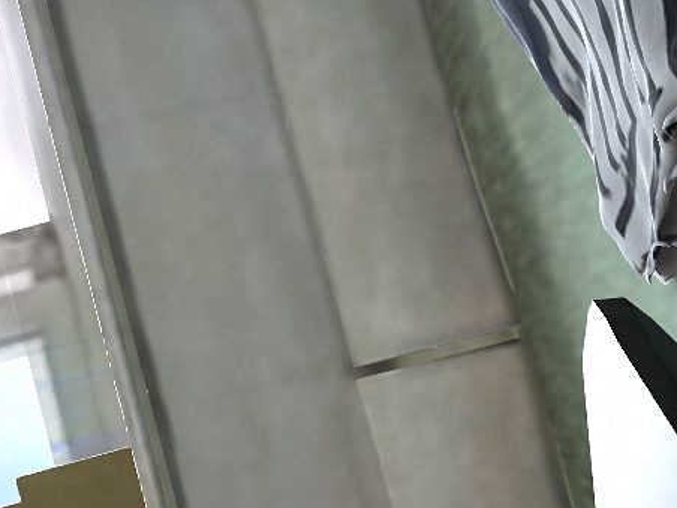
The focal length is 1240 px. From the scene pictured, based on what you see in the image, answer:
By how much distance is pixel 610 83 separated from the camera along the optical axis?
71.1cm

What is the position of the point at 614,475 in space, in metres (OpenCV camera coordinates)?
(0.034, 0.027, 0.154)

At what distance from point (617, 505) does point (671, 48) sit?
1.531 ft

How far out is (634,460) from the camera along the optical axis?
0.147 meters

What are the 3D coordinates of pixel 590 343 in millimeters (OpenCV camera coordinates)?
(33, 12, 164)

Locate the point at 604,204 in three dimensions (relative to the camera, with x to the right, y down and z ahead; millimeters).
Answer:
(166, -31, 785)

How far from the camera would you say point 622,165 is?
28.94 inches

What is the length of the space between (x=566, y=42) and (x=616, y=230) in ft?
0.399

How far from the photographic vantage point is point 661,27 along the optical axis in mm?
599

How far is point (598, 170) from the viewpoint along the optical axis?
2.536ft

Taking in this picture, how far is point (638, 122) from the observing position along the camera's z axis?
67.3cm

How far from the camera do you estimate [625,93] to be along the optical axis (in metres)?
0.681

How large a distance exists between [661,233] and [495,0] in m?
0.225

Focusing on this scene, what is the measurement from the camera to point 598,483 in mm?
161

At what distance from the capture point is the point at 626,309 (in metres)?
0.160
